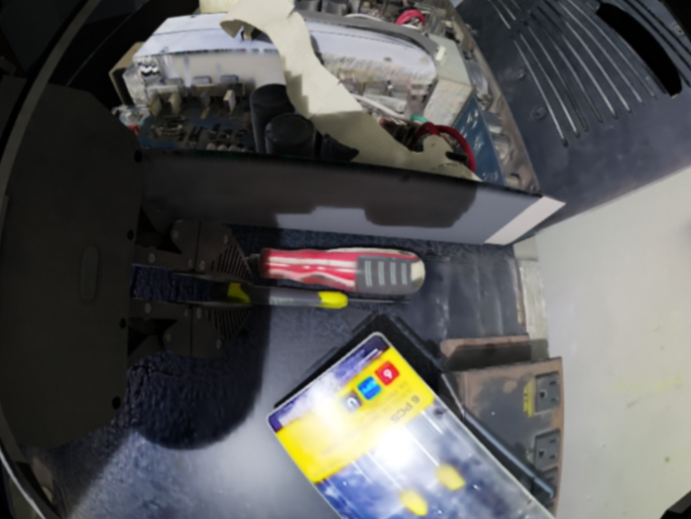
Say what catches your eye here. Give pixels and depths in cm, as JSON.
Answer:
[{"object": "dark vented cover", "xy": [590, 172], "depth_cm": 17.8}, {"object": "beige ribbon cable", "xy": [325, 109], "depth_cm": 15.8}, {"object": "blue yellow flat package", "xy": [419, 486], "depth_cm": 13.7}]

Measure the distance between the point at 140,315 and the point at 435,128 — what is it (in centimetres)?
18.9

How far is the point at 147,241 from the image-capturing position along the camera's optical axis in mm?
101

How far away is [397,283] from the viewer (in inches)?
7.72

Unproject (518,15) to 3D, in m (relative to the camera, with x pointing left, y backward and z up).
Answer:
(-0.222, -0.250, 0.316)

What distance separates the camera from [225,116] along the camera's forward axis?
22.0 cm

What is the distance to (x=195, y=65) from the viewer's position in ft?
0.62

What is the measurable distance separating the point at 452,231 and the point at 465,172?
0.192 ft

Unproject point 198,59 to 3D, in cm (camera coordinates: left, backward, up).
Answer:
(11.9, -18.3, 15.8)

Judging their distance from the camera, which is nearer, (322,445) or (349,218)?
(322,445)

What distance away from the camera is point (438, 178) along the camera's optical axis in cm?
16.1

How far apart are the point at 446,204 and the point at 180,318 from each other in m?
0.17

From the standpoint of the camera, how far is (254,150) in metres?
0.21

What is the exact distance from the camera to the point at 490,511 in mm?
121

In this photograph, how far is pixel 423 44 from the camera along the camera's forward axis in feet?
0.66

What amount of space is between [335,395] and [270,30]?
235 millimetres

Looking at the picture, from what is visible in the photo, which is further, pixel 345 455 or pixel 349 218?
pixel 349 218

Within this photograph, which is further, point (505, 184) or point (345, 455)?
point (505, 184)
